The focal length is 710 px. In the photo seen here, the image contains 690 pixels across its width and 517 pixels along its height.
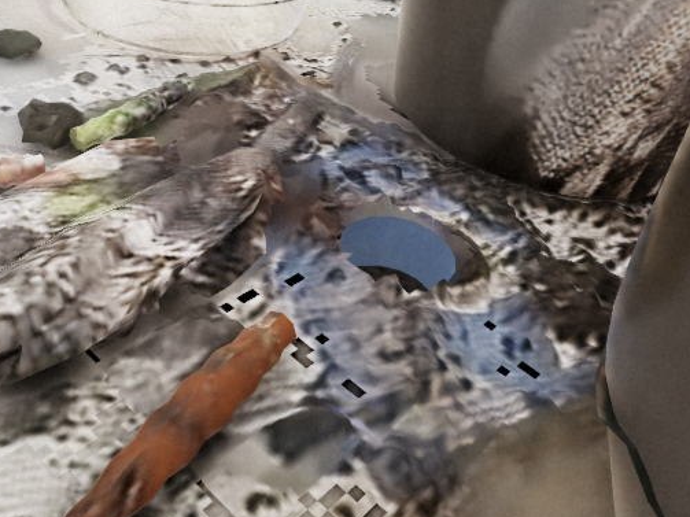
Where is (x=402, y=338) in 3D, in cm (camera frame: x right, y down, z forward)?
(1.7, 2.3, 20.8)

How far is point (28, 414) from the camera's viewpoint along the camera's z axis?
170 mm

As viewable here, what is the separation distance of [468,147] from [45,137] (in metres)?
0.16

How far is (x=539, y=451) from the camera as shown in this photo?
0.18m

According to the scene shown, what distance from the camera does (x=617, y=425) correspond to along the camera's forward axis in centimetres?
14.2

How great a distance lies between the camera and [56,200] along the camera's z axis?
21.8 cm

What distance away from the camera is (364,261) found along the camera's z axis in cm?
27.3

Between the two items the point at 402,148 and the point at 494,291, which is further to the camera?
the point at 402,148

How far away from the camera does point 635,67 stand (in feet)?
0.80

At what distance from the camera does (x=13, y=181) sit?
23.2 centimetres

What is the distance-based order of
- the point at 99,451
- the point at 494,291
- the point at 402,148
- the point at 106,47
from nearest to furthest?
1. the point at 99,451
2. the point at 494,291
3. the point at 402,148
4. the point at 106,47

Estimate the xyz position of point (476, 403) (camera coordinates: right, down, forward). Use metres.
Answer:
(0.036, 0.039, 0.195)

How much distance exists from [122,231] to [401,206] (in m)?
0.10

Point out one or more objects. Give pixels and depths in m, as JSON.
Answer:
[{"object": "green plant scrap", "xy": [150, 103], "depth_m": 0.274}]

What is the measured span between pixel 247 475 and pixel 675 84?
198mm

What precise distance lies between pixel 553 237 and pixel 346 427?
127mm

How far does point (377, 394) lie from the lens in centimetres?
19.3

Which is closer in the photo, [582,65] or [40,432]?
[40,432]
